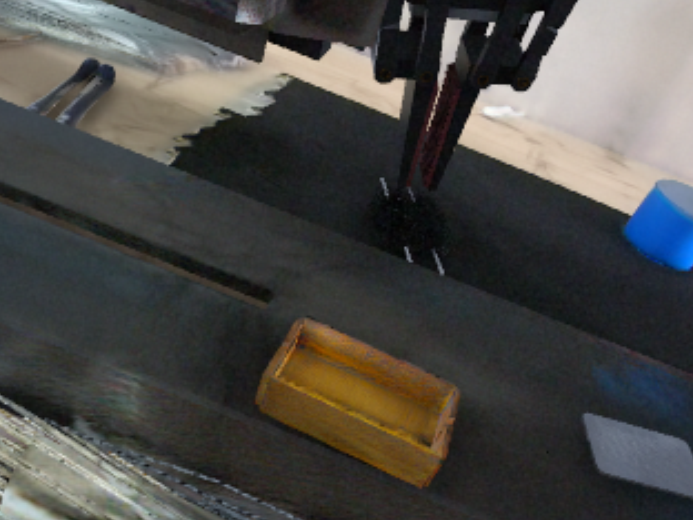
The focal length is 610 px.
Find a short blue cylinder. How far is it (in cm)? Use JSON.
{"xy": [676, 216], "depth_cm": 37.5}
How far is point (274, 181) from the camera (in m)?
0.337
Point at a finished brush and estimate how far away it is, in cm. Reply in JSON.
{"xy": [434, 227], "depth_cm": 31.8}
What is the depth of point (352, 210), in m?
0.337
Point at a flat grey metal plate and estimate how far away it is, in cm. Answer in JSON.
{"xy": [669, 456], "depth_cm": 19.7}
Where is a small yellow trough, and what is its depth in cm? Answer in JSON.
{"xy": [383, 387], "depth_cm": 18.3}
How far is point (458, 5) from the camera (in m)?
0.258
